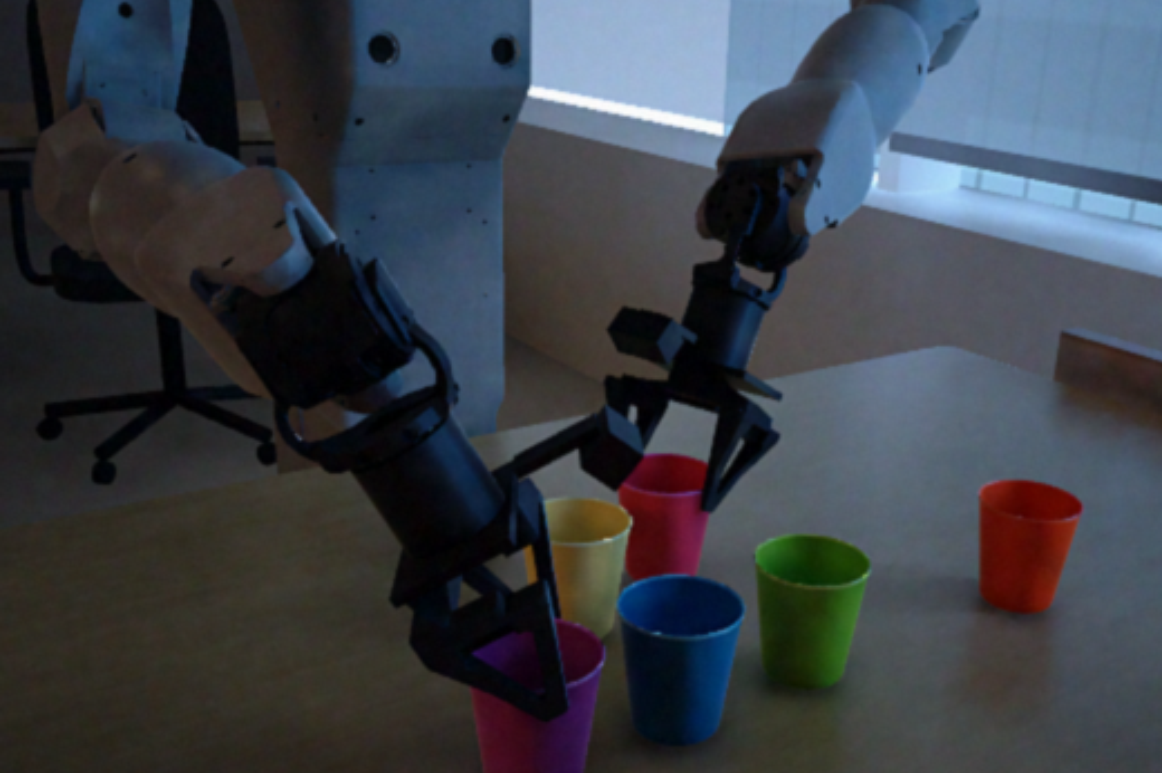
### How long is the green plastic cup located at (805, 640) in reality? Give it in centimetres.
10.3 cm

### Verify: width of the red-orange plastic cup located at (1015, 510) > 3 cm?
yep

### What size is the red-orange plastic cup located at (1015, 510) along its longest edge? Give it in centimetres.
10.3 cm

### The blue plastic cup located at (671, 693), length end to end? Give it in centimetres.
10.3 cm

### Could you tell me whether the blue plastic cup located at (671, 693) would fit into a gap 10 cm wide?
yep

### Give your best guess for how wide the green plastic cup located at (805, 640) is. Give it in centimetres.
6.3 cm

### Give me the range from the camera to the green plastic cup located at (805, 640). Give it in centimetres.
75.5 cm

